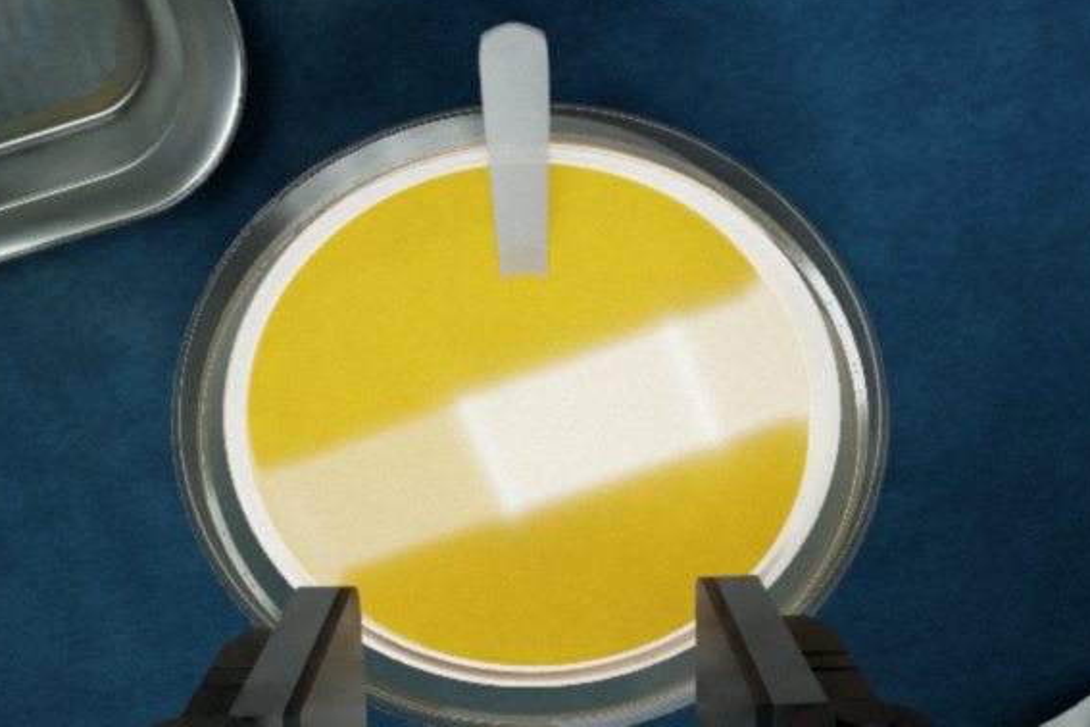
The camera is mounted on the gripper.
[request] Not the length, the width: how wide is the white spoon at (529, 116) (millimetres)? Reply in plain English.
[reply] The true width of the white spoon at (529, 116) is 10 millimetres.
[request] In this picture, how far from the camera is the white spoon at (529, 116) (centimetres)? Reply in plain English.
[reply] From the viewpoint of this photo, the white spoon at (529, 116) is 20.6 centimetres away.
